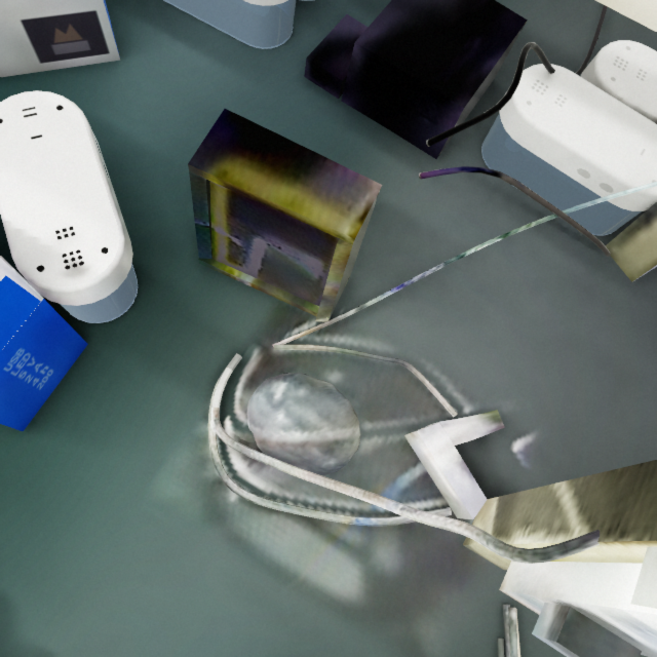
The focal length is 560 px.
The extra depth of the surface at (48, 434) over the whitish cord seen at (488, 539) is 17.1 cm.
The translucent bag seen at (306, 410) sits 48.6 cm from the camera.
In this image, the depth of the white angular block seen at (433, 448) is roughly 45.8 cm.
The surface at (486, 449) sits 50.2 cm from the camera.
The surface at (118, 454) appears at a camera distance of 46.1 cm.
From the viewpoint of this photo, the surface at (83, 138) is 44.5 cm away.
